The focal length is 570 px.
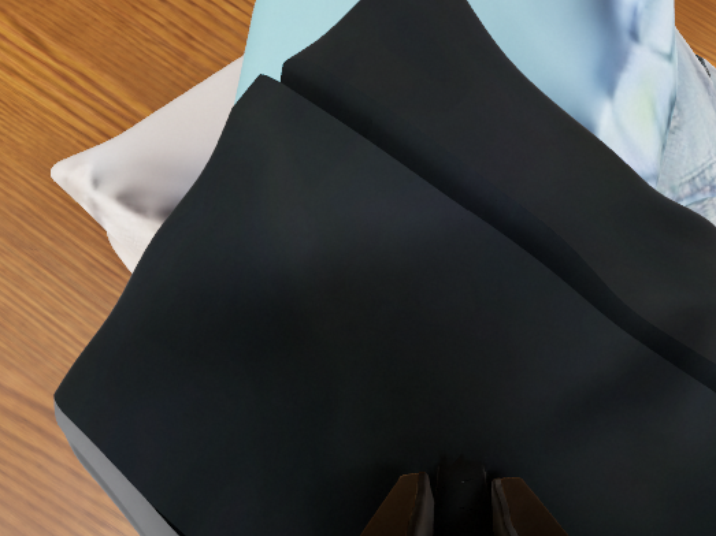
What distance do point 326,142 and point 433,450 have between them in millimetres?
65

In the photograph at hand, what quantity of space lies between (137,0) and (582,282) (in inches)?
14.24

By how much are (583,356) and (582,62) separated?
0.161m

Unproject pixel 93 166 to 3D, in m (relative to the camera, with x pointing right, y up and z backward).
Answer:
(-0.124, 0.048, -0.316)

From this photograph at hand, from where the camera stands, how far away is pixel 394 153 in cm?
13.2

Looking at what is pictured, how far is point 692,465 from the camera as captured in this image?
0.095 m

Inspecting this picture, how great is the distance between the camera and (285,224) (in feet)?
0.400

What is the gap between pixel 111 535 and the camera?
317 mm

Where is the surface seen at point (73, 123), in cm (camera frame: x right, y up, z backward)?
(-15.8, 8.0, -37.6)

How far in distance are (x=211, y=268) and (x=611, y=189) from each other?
0.319 ft

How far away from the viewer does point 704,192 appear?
0.241 m

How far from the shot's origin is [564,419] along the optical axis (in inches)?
3.97

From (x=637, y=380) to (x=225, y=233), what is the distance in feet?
0.292

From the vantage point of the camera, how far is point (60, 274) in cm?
35.6

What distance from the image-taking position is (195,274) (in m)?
0.129

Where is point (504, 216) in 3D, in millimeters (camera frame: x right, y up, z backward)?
(32, 11, -122)

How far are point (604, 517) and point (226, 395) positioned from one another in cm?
7.8

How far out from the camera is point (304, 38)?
25.3 centimetres
